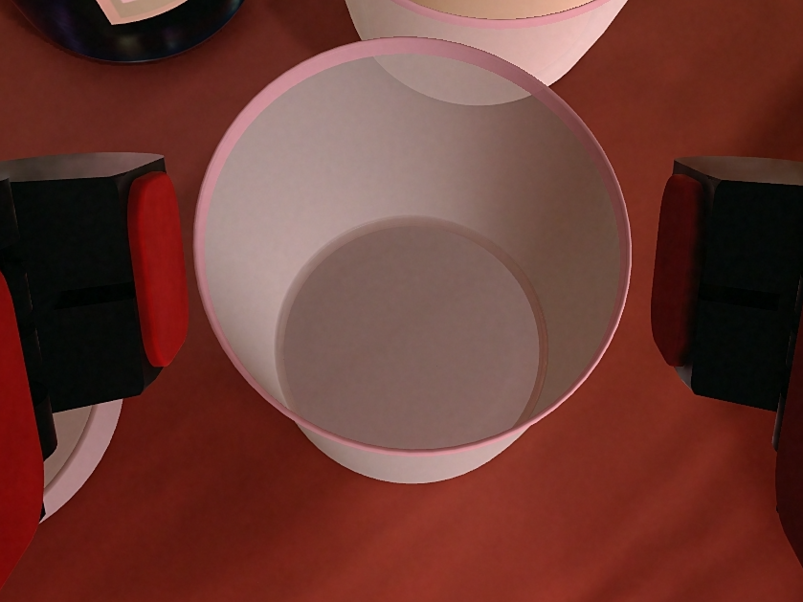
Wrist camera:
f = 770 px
(1) Tell me the distance from the viewpoint to the translucent plastic cup @ (323, 184). (in centimeters)
Solution: about 22.3 centimetres
(2) gripper aperture needed for the translucent plastic cup @ (323, 184)? (in centimeters)
Solution: about 11.1 centimetres
